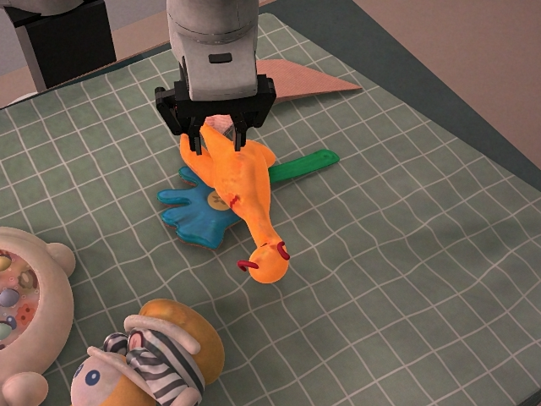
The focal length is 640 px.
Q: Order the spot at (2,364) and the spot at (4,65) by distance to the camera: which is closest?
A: The spot at (2,364)
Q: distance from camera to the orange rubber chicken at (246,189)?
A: 816 mm
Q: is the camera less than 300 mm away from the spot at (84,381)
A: Nope
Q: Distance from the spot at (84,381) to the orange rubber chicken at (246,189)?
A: 299 mm
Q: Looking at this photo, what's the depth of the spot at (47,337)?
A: 731 mm
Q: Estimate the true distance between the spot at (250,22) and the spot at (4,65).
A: 1592 mm
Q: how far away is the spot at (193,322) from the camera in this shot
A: 687 mm
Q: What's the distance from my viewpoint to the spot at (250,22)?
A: 602 mm
